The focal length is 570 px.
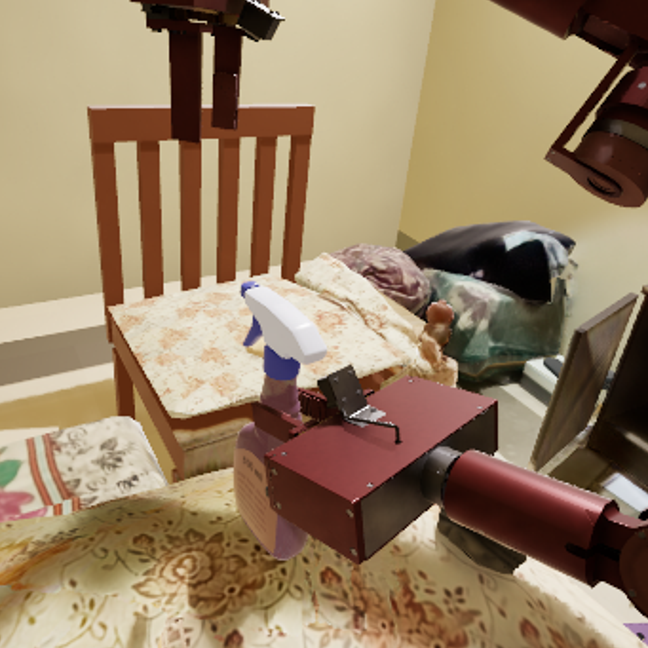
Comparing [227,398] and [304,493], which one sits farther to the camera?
[227,398]

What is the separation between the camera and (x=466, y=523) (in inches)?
14.08

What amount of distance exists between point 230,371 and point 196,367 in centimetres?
7.8

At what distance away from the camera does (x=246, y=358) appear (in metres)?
1.29

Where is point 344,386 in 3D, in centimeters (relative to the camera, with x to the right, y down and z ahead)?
(1.5, 4.7, 43.1)

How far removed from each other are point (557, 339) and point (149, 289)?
145.5 cm

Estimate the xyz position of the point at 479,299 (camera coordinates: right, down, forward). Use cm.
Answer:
(53.0, -8.5, 199.6)

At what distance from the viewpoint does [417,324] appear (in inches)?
57.60

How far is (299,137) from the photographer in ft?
5.33

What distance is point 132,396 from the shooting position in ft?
5.58

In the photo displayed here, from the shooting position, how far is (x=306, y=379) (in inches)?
49.29

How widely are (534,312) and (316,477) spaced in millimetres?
1850

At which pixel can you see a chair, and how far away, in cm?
[249,122], 151.6 cm

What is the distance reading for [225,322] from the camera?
142.8 cm

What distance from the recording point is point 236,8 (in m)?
0.40

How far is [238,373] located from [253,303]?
790 millimetres

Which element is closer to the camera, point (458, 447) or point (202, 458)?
point (458, 447)

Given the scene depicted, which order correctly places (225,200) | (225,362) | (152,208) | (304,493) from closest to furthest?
(304,493) < (225,362) < (152,208) < (225,200)
